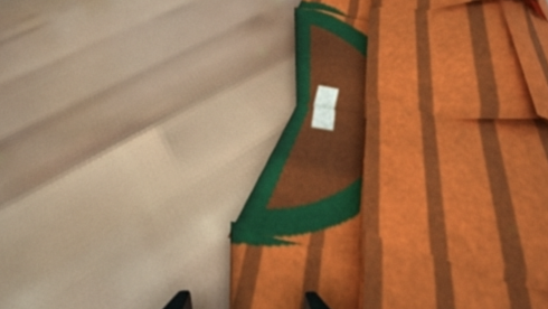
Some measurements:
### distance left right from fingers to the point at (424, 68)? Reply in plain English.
The TCP must translate sideways to align with the point at (424, 68), by 3.7 in to the right.

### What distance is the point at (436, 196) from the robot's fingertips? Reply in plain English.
The straight-line distance between the gripper tips and the point at (436, 196) is 3.6 in.

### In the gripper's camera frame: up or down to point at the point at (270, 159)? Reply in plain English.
The gripper, to aim squarely at the point at (270, 159), must move in the image up.

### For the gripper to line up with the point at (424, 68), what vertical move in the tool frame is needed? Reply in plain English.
In the wrist camera image, the vertical offset of the point at (424, 68) from the gripper's pointing line is 3.4 in up.

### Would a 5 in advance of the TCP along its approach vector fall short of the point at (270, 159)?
No.

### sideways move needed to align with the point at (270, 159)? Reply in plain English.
Laterally, the point at (270, 159) lies away from the gripper tips by 0.4 in to the right.

